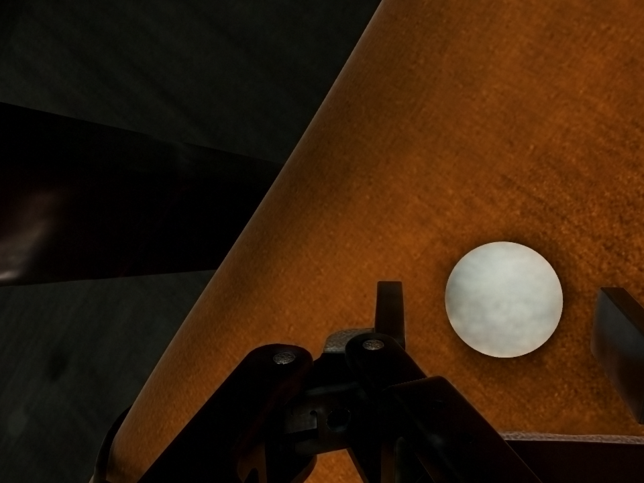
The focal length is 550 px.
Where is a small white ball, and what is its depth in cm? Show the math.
Location: (512, 281)
Edges: (444, 299), (562, 299)
Span in the image = 562 - 444 = 118 px
Actual span ≈ 3.6 cm
Distance from the camera = focal length × actual span / span in the image = 550 × 3.6 / 118 = 16.8 cm
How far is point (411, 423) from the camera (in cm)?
8.8
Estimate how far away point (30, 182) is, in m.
0.245
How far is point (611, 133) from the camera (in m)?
0.184
